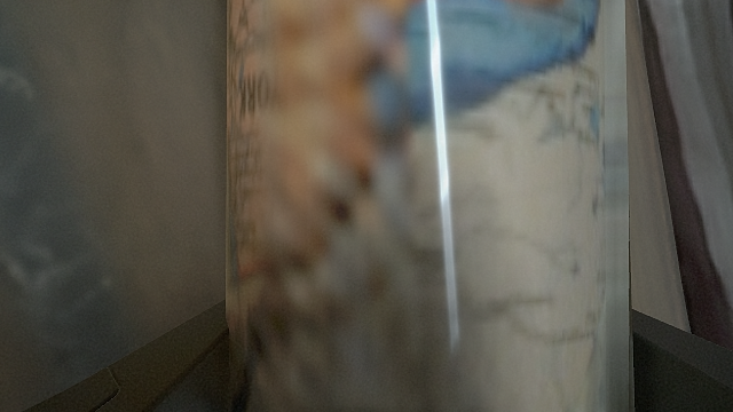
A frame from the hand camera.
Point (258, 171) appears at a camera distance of 0.082 meters.
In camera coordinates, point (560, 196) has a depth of 0.078 meters.
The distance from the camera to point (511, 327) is 0.074 meters.
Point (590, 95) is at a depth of 0.084 meters.
